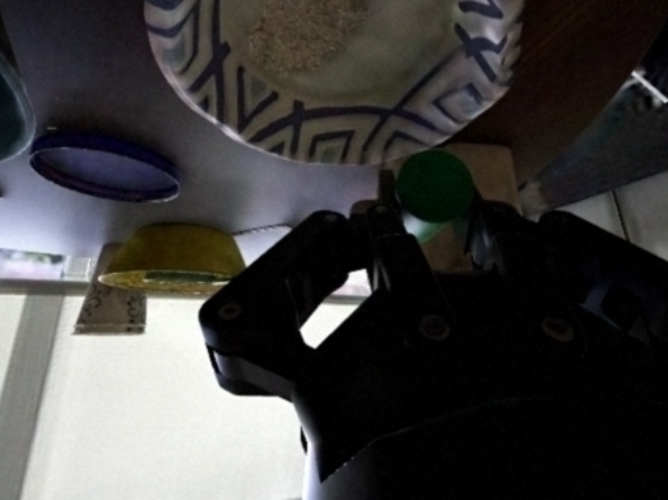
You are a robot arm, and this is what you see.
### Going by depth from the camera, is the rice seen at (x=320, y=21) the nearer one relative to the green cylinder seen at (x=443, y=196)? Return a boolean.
False

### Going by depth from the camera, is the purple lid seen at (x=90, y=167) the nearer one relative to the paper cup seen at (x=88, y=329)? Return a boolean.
True

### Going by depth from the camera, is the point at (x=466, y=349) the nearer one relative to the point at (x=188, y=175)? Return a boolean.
True

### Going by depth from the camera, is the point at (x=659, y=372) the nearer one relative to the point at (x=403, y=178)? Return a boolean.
True

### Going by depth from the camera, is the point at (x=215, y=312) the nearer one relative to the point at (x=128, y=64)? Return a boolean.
True

